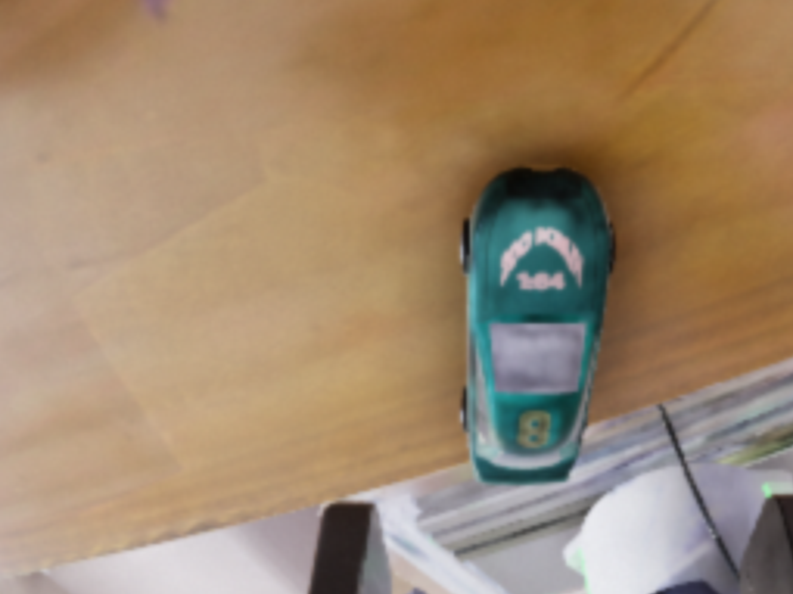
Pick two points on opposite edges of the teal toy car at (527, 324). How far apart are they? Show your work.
Real size ≈ 2.3 cm
Opposite edges: (466, 324), (602, 324)
Size in the image = 602 - 466 = 136 px
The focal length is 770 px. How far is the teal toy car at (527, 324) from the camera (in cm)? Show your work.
Depth = focal length · real size / size in the image = 770 · 2.3 / 136 = 13.0 cm
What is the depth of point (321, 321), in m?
0.147
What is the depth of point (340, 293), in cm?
14.3
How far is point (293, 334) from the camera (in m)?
0.149
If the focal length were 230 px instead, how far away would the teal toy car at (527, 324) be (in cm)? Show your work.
Depth = focal length · real size / size in the image = 230 · 2.3 / 136 = 3.9 cm
